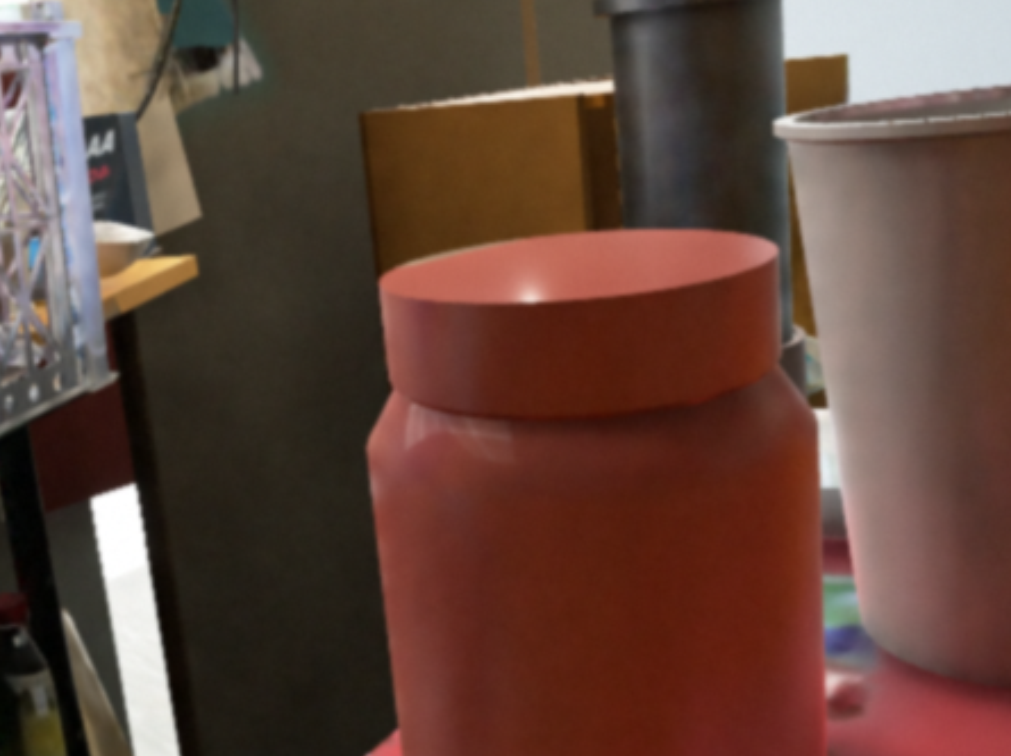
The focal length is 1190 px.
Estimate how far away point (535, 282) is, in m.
0.140
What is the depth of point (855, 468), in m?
0.202
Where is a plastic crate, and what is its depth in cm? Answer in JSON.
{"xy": [60, 135], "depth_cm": 63.5}
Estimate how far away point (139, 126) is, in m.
1.462
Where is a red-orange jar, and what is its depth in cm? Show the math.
Position in the image: (664, 546)
Endpoints: (382, 571), (822, 559)
Size in the image = sqrt((822 - 382)^2 + (571 - 559)^2) = 440 px
Physical size: about 5.3 cm
Depth = focal length * physical size / size in the image = 1190 * 5.3 / 440 = 14.3 cm
